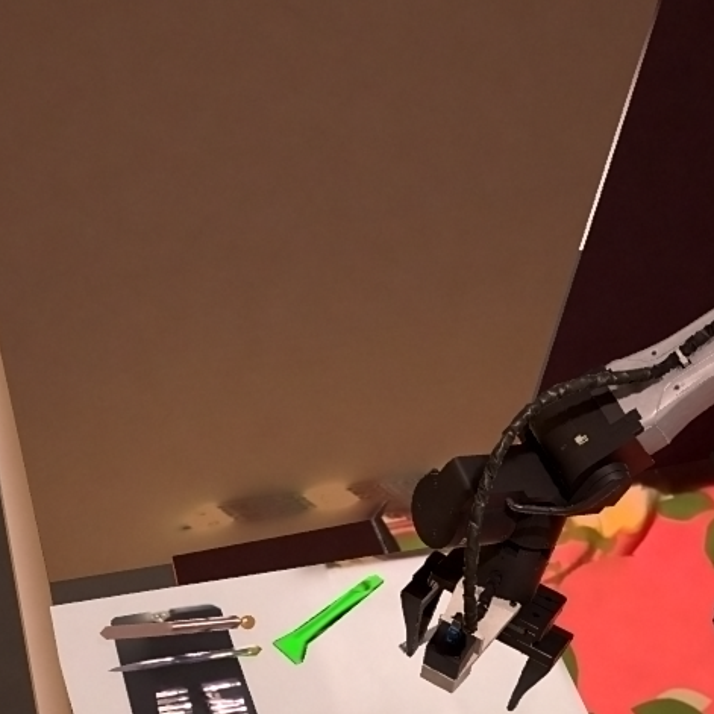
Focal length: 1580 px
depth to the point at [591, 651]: 1.7 metres
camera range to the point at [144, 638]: 1.4 metres
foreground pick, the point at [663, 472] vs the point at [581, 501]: the point at [581, 501]
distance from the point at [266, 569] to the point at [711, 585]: 0.5 metres
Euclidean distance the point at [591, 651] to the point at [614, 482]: 0.6 metres
